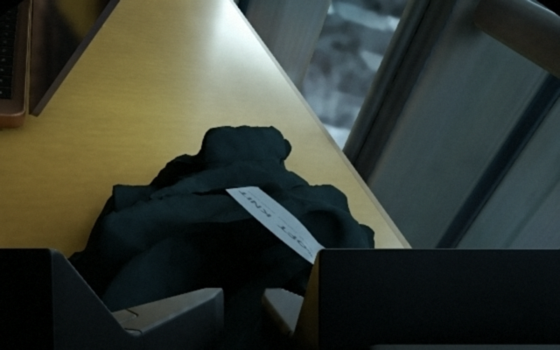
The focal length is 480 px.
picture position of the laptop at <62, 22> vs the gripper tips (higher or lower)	higher
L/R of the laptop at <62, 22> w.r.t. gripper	left
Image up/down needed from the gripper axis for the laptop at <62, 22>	up
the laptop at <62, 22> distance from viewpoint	390 mm
